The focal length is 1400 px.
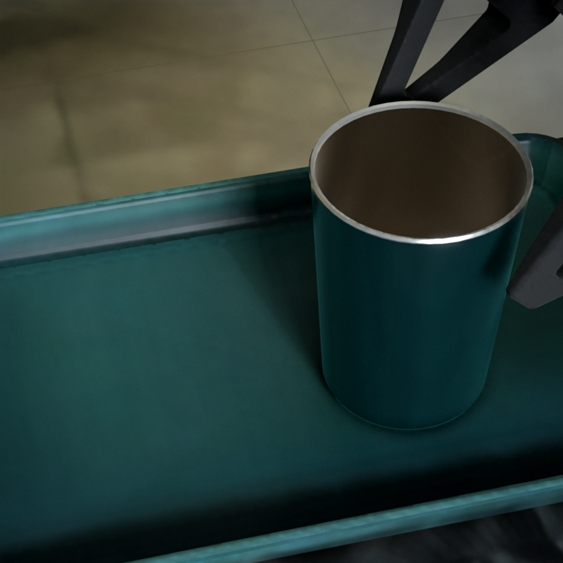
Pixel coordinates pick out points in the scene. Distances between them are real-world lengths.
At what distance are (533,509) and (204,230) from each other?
0.616ft

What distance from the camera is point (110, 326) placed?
0.557 metres

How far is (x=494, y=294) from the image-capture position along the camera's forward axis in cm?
47.7

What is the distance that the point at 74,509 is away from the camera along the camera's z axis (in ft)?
1.612

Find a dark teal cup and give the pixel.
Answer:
[401,360]

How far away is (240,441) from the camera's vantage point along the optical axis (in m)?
0.514

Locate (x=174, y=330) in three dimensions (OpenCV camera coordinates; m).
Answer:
(-0.043, 0.019, 0.556)

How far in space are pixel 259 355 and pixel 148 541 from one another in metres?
0.096

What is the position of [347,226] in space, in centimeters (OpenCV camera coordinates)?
(2.1, -1.8, 45.2)

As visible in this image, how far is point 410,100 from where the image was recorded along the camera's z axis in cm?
51.5

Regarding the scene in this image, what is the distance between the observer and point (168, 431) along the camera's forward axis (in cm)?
51.7

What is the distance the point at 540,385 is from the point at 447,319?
80 millimetres

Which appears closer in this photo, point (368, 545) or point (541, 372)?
point (368, 545)

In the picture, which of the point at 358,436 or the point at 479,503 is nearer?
the point at 479,503

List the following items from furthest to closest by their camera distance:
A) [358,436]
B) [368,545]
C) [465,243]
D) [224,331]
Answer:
[224,331]
[358,436]
[368,545]
[465,243]

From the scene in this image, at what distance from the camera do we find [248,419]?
1.711ft

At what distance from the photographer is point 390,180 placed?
515mm

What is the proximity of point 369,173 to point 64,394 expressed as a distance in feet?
0.468
